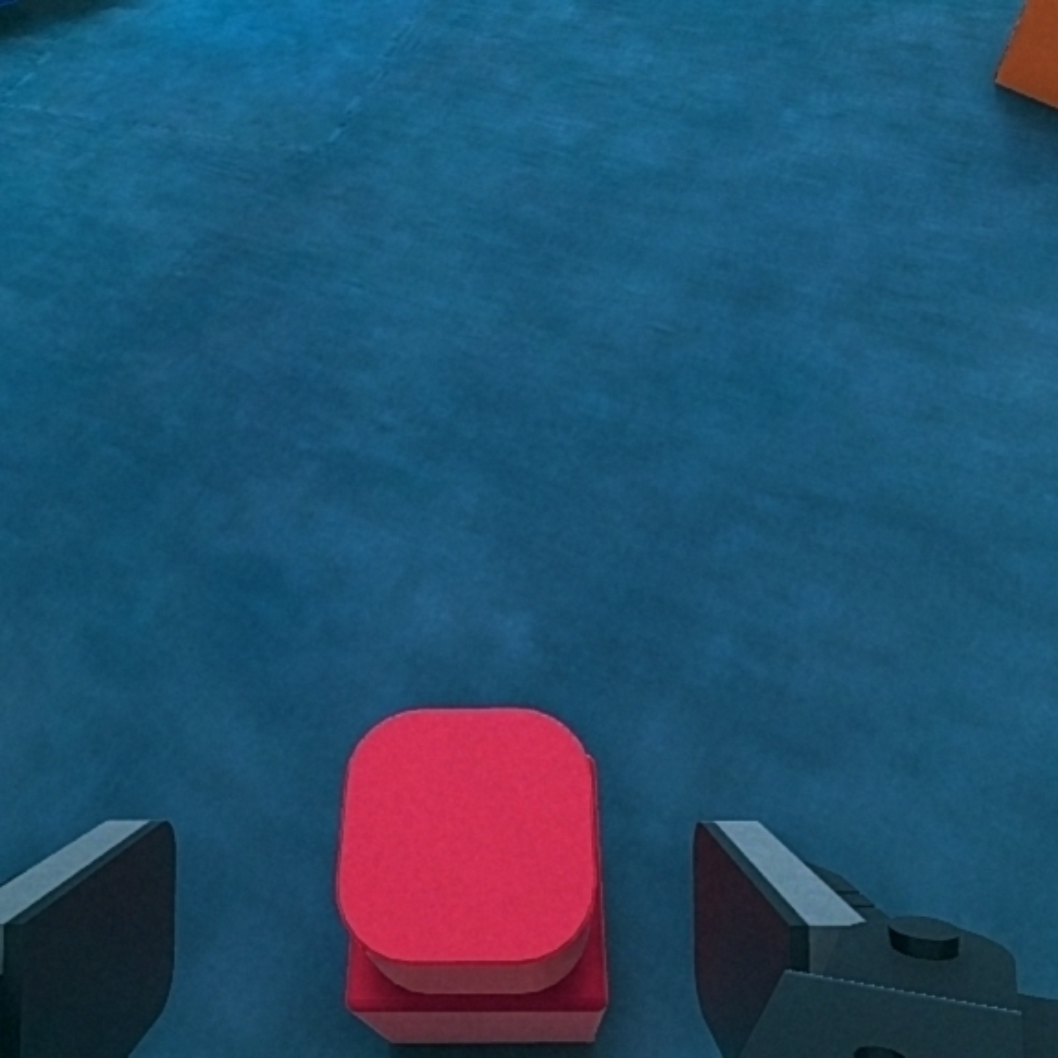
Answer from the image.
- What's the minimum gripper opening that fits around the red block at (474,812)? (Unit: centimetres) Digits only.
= 2.8
